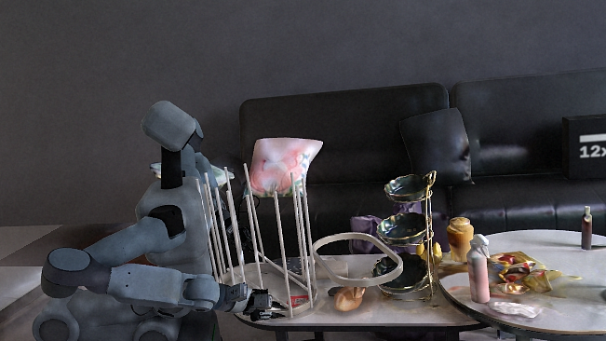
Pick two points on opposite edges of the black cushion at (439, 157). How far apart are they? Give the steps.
Real span ≈ 43.5 cm
Edge pixels: (428, 112), (446, 186)
Span in pixels = √((446 − 428)² + (186 − 112)²) = 76 px
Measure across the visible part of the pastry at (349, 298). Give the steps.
Real span ≈ 8.8 cm
Edge pixels: (334, 298), (361, 299)
Span in pixels = √((361 − 334)² + (299 − 298)²) = 27 px
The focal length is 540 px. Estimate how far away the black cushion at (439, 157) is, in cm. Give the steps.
Depth = focal length × real span ÷ span in pixels = 540 × 43.5 ÷ 76 = 309.1 cm
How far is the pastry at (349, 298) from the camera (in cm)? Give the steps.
Depth = focal length × real span ÷ span in pixels = 540 × 8.8 ÷ 27 = 176.0 cm
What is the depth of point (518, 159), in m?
2.944
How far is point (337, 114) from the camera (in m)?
3.184
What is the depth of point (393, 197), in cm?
159.8
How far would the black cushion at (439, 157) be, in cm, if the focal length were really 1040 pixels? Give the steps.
Depth = focal length × real span ÷ span in pixels = 1040 × 43.5 ÷ 76 = 595.3 cm
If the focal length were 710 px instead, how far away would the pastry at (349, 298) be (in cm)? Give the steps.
Depth = focal length × real span ÷ span in pixels = 710 × 8.8 ÷ 27 = 231.4 cm
